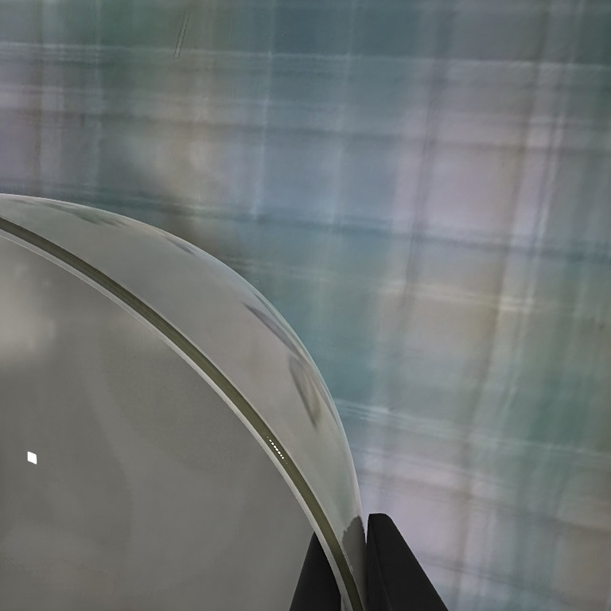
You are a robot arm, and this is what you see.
Question: Can you tell how far the surface at (255, 502) is from the camera?
(1) 13.2 in
(2) 6.1 in
Answer: (2) 6.1 in

Question: whether the surface at (544, 462) is farther from the viewer than the surface at (178, 590)
(1) No
(2) Yes
Answer: (2) Yes

Question: Depth of the surface at (247, 434) from the viewer?
(1) 11.3 in
(2) 3.2 in
(3) 1.7 in
(4) 6.0 in
Answer: (4) 6.0 in

Question: Estimate depth: the surface at (379, 416).
(1) 5.1 in
(2) 10.1 in
(3) 1.3 in
(4) 2.6 in
Answer: (2) 10.1 in

Question: Work out how far the surface at (384, 555) is from the camera's viewpoint.
(1) 0.9 in
(2) 0.5 in
(3) 1.8 in
(4) 3.5 in
Answer: (4) 3.5 in

